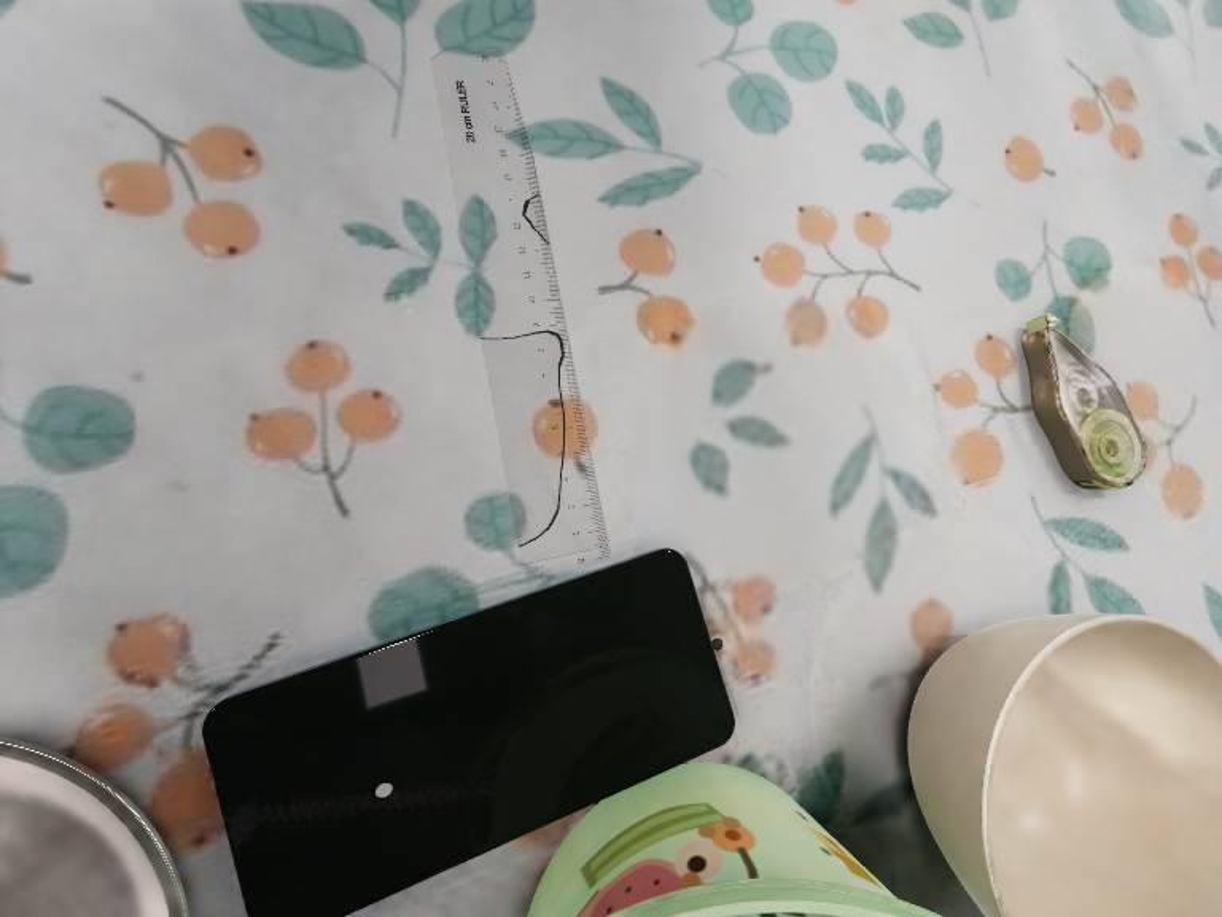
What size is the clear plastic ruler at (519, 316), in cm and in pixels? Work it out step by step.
Actual size ≈ 20.2 cm
Endpoints: (467, 46), (565, 555)
Size in the image = sqrt((565 - 467)^2 + (555 - 46)^2) = 518 px
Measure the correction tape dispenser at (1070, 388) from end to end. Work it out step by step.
Actual size ≈ 8.5 cm
Endpoints: (1034, 318), (1121, 488)
Size in the image = sqrt((1121 - 1034)^2 + (488 - 318)^2) = 191 px
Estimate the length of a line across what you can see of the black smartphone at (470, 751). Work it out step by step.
Actual size ≈ 7.4 cm
Endpoints: (428, 627), (503, 844)
Size in the image = sqrt((503 - 428)^2 + (844 - 627)^2) = 230 px
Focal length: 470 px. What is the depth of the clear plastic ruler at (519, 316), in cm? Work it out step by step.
Depth = focal length * actual size / size in the image = 470 * 20.2 / 518 = 18.3 cm
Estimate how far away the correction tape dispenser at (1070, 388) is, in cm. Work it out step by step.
Depth = focal length * actual size / size in the image = 470 * 8.5 / 191 = 20.9 cm
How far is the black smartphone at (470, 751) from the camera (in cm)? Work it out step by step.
Depth = focal length * actual size / size in the image = 470 * 7.4 / 230 = 15.1 cm
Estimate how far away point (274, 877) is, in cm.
13.9
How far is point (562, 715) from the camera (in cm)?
15.9
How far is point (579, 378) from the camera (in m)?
0.18
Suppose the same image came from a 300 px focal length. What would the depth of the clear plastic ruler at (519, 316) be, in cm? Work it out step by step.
Depth = focal length * actual size / size in the image = 300 * 20.2 / 518 = 11.7 cm
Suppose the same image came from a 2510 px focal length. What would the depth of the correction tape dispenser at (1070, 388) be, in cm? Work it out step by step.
Depth = focal length * actual size / size in the image = 2510 * 8.5 / 191 = 111.7 cm
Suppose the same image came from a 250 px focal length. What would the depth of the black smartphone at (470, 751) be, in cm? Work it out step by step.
Depth = focal length * actual size / size in the image = 250 * 7.4 / 230 = 8.0 cm
